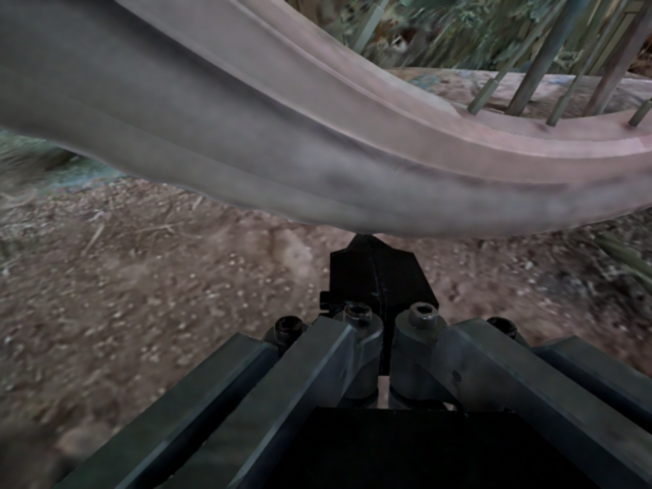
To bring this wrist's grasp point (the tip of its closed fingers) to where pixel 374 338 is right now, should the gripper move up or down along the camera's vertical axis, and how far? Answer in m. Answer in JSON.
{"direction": "down", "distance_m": 0.020}

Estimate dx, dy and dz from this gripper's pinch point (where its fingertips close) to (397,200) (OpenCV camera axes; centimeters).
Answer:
(0.6, -0.9, -3.9)

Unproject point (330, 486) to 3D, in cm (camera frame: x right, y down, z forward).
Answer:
(0.1, 2.6, 3.8)

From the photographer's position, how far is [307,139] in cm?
7.5

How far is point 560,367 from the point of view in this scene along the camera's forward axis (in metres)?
0.048

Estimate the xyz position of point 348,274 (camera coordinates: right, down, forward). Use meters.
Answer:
(0.006, 0.008, 0.086)

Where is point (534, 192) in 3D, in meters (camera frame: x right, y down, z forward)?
(0.076, -0.019, 0.126)

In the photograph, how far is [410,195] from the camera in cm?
9.7

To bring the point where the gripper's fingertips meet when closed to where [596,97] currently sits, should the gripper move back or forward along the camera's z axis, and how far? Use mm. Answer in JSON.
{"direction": "forward", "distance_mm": 74}

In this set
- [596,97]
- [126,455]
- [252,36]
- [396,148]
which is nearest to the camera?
[126,455]

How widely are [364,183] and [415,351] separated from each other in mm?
43

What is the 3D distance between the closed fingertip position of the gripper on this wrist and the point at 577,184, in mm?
88

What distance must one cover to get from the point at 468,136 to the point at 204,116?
0.074 metres

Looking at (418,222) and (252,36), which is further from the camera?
(418,222)

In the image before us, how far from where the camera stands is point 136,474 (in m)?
0.033

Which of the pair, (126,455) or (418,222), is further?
(418,222)

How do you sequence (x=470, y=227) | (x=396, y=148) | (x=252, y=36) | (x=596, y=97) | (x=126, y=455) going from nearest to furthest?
1. (x=126, y=455)
2. (x=252, y=36)
3. (x=396, y=148)
4. (x=470, y=227)
5. (x=596, y=97)

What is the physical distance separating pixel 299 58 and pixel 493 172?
7.8cm

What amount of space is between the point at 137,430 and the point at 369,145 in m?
0.073

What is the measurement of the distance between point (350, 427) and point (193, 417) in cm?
1.9

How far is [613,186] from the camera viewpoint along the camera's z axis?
0.473 feet

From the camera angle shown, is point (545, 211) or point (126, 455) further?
point (545, 211)

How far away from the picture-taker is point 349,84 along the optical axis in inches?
2.91

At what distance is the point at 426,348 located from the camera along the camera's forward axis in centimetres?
6.0

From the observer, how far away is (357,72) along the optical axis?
0.251ft

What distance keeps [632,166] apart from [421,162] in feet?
0.370

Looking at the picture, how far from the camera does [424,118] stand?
89 millimetres
